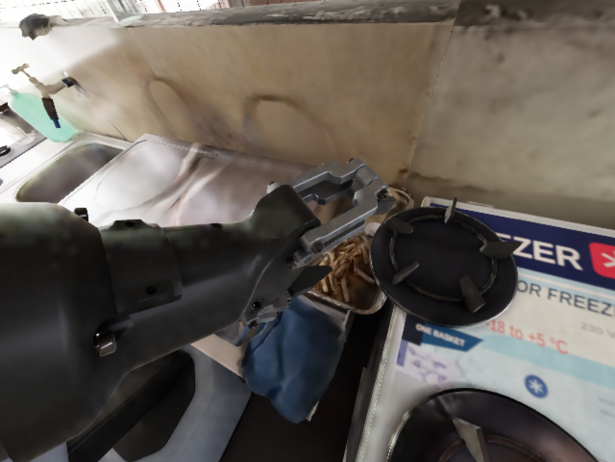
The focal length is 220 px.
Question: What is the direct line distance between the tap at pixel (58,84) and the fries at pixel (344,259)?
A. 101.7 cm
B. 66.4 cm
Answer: A. 101.7 cm

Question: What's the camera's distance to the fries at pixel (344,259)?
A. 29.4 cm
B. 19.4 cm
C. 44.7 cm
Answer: C. 44.7 cm

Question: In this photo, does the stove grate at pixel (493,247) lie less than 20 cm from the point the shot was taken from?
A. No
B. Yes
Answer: A. No

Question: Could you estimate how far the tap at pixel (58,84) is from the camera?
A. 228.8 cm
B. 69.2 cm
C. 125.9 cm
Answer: B. 69.2 cm

